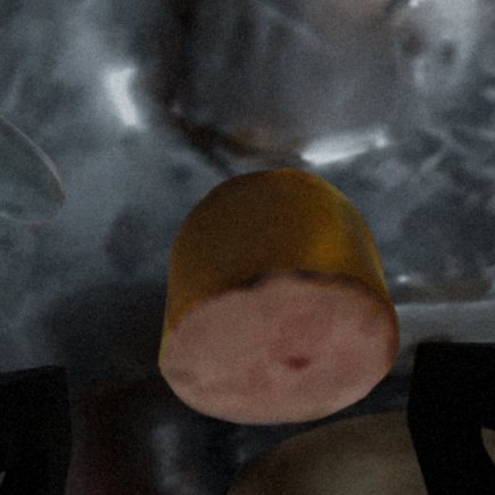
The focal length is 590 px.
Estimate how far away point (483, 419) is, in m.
0.059
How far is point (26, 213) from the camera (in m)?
0.111
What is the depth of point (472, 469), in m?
0.064
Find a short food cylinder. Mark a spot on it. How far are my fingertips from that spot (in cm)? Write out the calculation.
Where the fingertips would meet: at (243, 399), depth ≈ 8.3 cm
Short food cylinder: at (234, 312), depth ≈ 8.0 cm
Forward = object depth - fingertip depth = 8.0 - 8.3 = -0.3 cm
Right of the fingertips ≈ -0.2 cm
Down from the fingertips ≈ -1.5 cm
Total distance = √(forward² + right² + down²) = √((-0.3)² + (-0.2)² + (-1.5)²) = 1.5 cm
